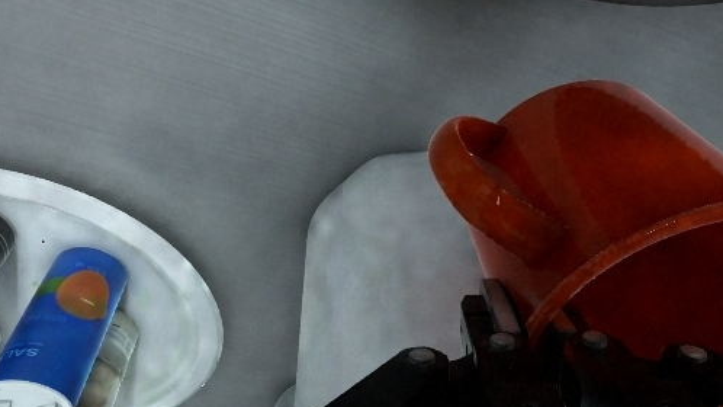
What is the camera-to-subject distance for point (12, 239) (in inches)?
12.10

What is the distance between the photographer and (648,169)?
0.436 feet

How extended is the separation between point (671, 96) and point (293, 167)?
199 mm

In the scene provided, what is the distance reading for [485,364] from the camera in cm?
11.0

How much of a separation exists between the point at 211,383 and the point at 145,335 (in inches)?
2.65

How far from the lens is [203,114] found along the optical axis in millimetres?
273

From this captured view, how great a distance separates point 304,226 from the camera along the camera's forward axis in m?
0.32

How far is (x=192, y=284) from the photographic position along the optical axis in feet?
1.04

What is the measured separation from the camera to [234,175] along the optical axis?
0.30 metres

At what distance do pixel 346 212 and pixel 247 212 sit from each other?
0.216 ft

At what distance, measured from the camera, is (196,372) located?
0.37m

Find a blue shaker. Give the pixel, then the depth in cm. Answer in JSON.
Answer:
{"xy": [58, 359], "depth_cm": 26.2}

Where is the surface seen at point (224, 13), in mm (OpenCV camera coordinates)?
(-59, -82, 245)

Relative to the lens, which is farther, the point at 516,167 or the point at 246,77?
the point at 246,77

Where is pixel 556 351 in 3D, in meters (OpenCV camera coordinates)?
(0.046, 0.035, 0.126)

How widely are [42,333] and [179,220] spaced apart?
85 millimetres

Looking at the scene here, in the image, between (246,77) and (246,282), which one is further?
(246,282)

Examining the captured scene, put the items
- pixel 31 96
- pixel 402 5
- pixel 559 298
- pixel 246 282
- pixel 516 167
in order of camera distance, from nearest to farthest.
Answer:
pixel 559 298
pixel 516 167
pixel 402 5
pixel 31 96
pixel 246 282
